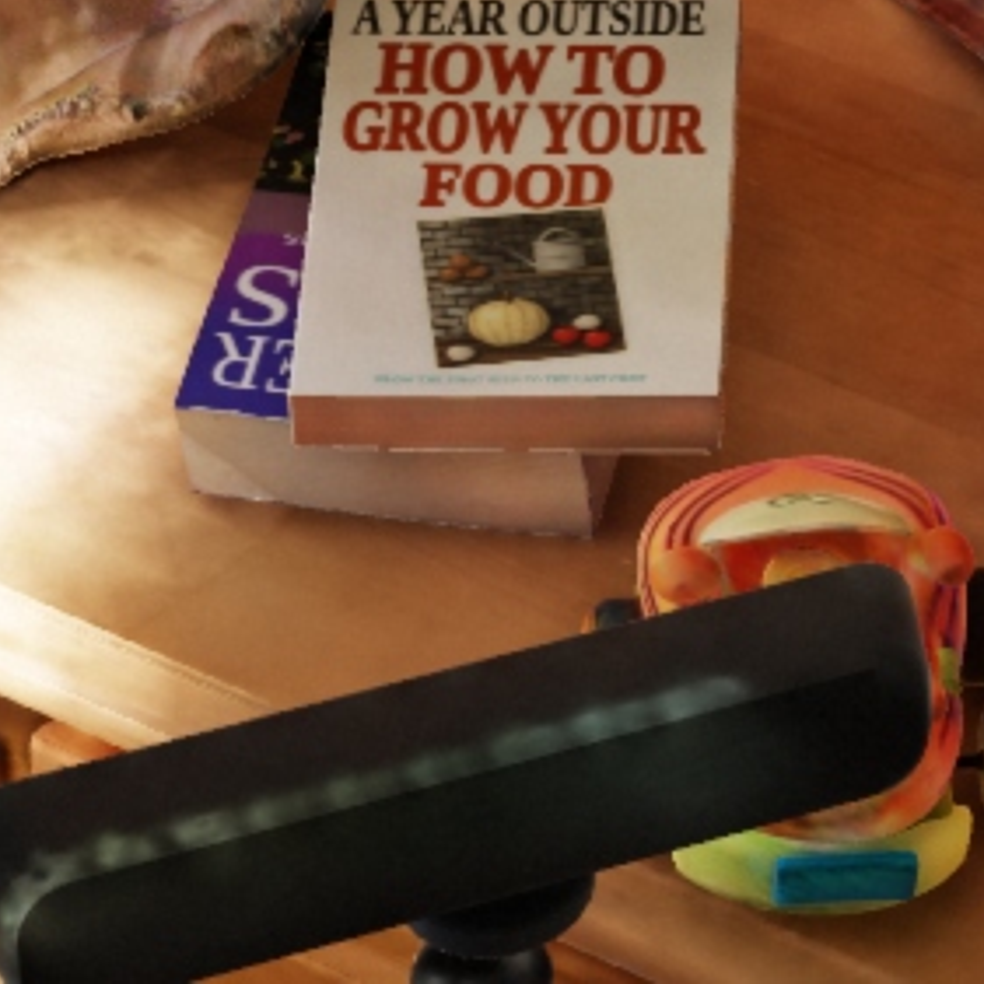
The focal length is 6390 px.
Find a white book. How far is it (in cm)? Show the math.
Location: (474, 274)
Edge pixels: (311, 193), (731, 208)
Apparent size = √((731 - 311)² + (208 - 193)²) = 420 px
Real size ≈ 10.6 cm
Depth = focal length · real size / apparent size = 6390 · 10.6 / 420 = 161.3 cm
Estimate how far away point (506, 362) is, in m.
1.548
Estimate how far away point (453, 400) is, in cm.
154.0
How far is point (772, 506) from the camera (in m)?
1.481
